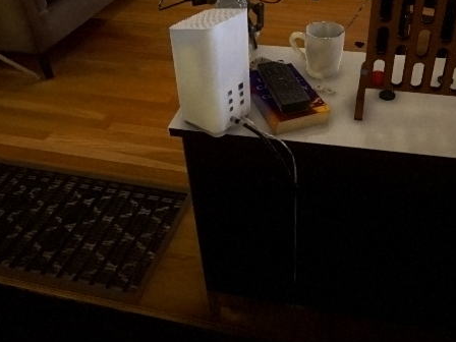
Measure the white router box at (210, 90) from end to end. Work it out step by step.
True size ≈ 22.3 cm
Endpoints: (207, 9), (213, 136)
Size in the image = √((213 − 207)² + (136 − 9)²) = 127 px
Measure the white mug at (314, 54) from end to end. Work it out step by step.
True size ≈ 11.6 cm
Endpoints: (311, 76), (319, 21)
Size in the image = √((319 − 311)² + (76 − 21)²) = 56 px
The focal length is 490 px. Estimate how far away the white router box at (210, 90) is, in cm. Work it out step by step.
Depth = focal length × true size / size in the image = 490 × 22.3 / 127 = 86.0 cm
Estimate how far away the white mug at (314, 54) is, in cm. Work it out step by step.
Depth = focal length × true size / size in the image = 490 × 11.6 / 56 = 101.5 cm
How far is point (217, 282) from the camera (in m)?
1.188
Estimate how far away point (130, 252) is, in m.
1.524
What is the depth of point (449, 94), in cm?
89.8
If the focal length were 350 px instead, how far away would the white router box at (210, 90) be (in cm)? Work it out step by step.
Depth = focal length × true size / size in the image = 350 × 22.3 / 127 = 61.5 cm
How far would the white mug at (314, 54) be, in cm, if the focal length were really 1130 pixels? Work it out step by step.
Depth = focal length × true size / size in the image = 1130 × 11.6 / 56 = 234.1 cm
